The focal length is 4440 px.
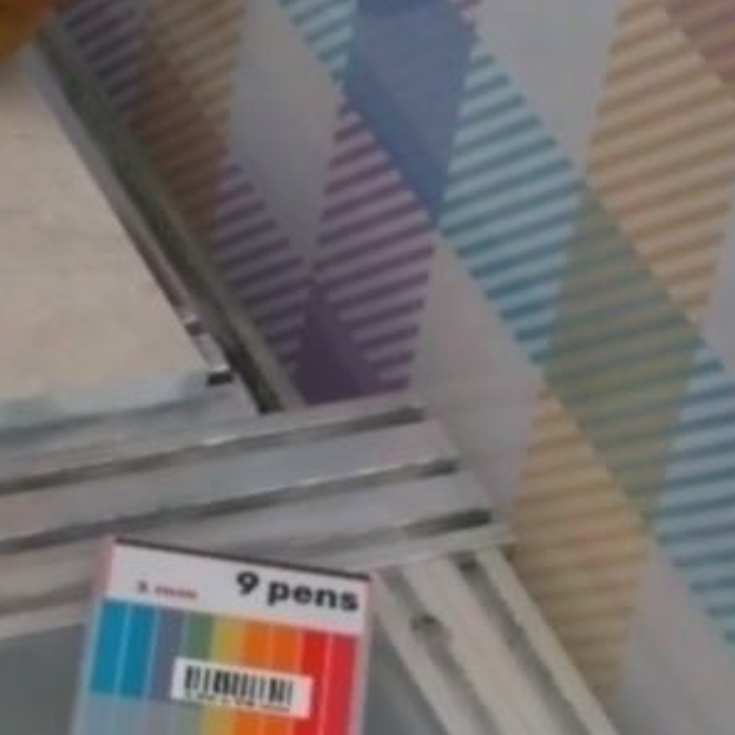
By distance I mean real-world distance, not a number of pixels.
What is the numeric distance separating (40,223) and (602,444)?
0.941ft

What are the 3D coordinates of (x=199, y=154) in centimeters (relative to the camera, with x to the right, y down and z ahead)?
(-6.9, -8.8, 183.2)

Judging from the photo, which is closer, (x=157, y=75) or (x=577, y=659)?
(x=577, y=659)

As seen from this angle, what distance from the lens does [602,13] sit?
1.489m

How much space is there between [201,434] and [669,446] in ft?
0.704

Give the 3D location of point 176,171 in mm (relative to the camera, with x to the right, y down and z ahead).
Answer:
(-80, -82, 1857)

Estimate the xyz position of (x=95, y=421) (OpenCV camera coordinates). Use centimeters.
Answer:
(-10.2, 2.0, 166.0)

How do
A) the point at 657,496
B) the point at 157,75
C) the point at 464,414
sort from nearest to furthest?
the point at 657,496 < the point at 464,414 < the point at 157,75

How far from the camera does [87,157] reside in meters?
1.843

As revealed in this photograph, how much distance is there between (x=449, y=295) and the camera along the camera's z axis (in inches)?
64.33

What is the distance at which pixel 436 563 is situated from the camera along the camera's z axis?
160.1cm

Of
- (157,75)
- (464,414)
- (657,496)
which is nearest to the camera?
(657,496)

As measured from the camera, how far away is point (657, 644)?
5.007ft

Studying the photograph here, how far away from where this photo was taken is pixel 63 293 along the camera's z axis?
1.688 metres

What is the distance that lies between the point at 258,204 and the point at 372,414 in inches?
6.15

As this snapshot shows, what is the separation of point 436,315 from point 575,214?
12.9 centimetres

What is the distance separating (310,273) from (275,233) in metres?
0.033

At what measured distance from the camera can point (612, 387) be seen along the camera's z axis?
5.006 ft

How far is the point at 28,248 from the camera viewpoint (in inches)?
67.17

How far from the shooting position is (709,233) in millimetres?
1446

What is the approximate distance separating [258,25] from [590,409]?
284 millimetres

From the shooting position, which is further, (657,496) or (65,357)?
(65,357)

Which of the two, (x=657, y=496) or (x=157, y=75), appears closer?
(x=657, y=496)
